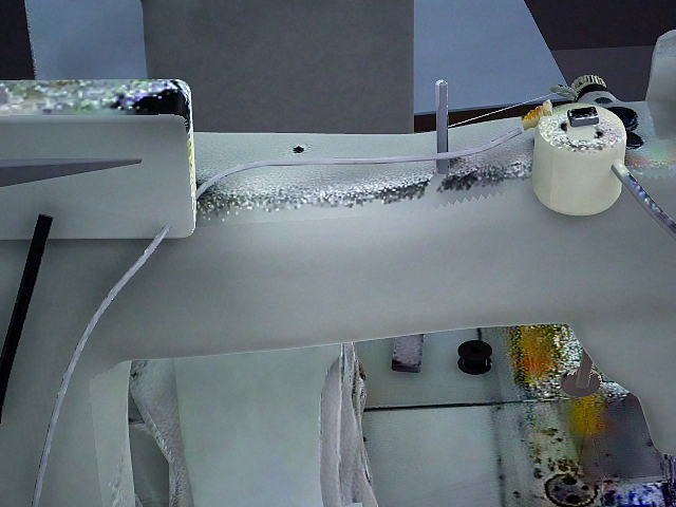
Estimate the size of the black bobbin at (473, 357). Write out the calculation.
Physical size ≈ 1.5 cm
Endpoints: (460, 357), (489, 357)
Size in the image = 489 - 460 = 29 px
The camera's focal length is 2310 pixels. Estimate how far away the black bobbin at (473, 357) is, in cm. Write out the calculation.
Depth = focal length · physical size / size in the image = 2310 · 1.5 / 29 = 119.5 cm
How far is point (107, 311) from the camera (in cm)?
96.0
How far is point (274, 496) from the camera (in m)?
1.057
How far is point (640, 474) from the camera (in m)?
1.121
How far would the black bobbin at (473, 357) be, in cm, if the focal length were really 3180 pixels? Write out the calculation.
Depth = focal length · physical size / size in the image = 3180 · 1.5 / 29 = 164.5 cm
